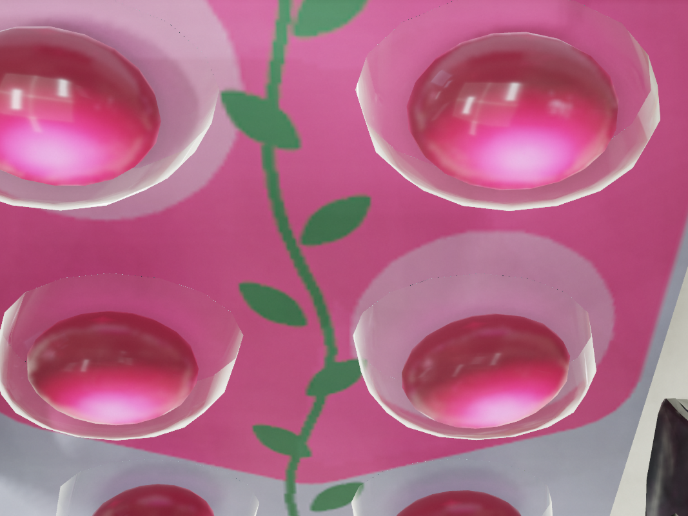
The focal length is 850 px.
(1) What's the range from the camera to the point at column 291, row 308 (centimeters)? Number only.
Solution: 8.3
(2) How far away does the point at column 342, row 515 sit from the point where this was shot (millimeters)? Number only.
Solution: 103
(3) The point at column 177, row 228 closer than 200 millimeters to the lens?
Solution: yes
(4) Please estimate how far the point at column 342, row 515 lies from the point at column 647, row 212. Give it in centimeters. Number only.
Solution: 5.2
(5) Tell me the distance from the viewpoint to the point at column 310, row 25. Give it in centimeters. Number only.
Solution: 6.6
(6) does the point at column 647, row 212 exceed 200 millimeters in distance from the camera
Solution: no
